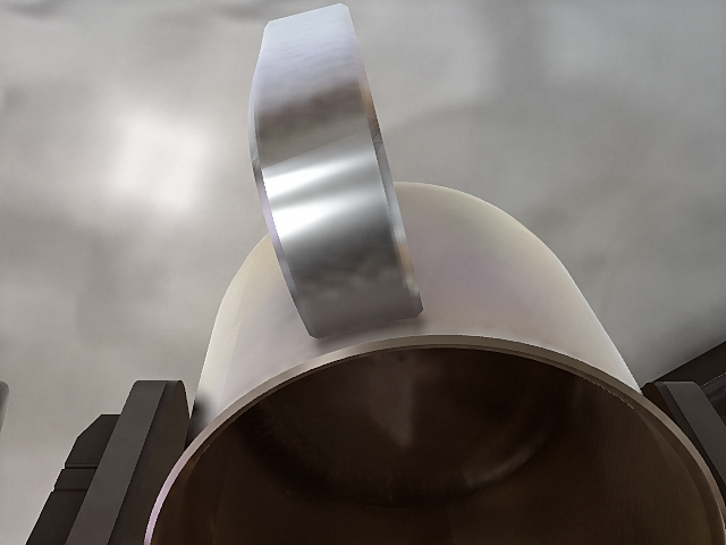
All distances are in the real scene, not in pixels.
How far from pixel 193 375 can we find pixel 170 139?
71 millimetres

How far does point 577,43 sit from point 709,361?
0.322 feet

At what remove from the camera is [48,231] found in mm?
200

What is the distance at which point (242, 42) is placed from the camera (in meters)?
0.184

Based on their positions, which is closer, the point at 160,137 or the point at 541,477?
the point at 541,477

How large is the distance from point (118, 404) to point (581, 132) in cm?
15.8

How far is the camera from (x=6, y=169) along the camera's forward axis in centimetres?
19.5

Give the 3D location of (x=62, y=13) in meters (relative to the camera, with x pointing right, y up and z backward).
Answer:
(-0.078, 0.067, -0.182)

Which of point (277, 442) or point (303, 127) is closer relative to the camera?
point (303, 127)

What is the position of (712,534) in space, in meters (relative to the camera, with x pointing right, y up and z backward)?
(0.041, -0.031, -0.083)

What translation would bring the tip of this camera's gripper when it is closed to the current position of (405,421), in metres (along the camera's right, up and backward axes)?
(0.001, -0.008, -0.034)

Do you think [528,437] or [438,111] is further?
[438,111]

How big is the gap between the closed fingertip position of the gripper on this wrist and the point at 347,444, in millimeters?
40

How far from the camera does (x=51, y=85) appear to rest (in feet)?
0.616

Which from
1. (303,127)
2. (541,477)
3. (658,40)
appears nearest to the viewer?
(303,127)

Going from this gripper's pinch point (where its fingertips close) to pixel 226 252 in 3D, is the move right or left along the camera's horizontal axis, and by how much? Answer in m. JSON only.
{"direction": "left", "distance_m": 0.048}

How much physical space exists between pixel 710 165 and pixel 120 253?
0.547 ft

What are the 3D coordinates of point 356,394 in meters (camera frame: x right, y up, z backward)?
(-0.001, -0.026, -0.151)

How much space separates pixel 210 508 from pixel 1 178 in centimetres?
12.7

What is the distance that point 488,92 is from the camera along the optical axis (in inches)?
7.38

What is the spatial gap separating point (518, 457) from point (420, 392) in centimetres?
2.6

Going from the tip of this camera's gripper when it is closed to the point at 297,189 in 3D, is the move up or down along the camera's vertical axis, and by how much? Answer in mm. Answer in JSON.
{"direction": "up", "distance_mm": 33}

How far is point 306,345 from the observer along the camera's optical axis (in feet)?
0.276

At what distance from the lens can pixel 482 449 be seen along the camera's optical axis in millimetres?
155

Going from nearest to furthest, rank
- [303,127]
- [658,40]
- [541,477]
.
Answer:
[303,127], [541,477], [658,40]

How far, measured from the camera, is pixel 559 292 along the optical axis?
0.337 feet

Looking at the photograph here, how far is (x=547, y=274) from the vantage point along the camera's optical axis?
0.355 ft
